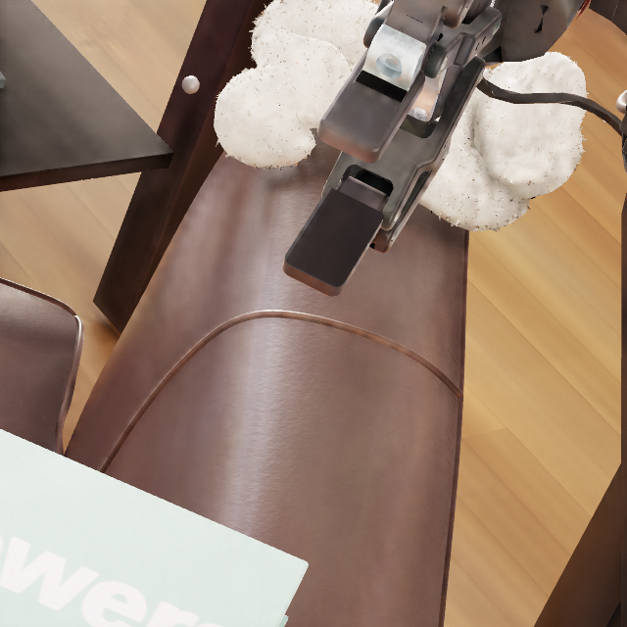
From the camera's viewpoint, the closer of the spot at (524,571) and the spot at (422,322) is the spot at (422,322).
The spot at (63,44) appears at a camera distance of 2.15 m.
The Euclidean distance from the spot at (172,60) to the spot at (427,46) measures 1.81 m.
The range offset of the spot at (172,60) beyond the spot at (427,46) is 1.79 m.
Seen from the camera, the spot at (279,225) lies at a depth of 1.20 m.
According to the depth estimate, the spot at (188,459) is 1.09 m from the camera.
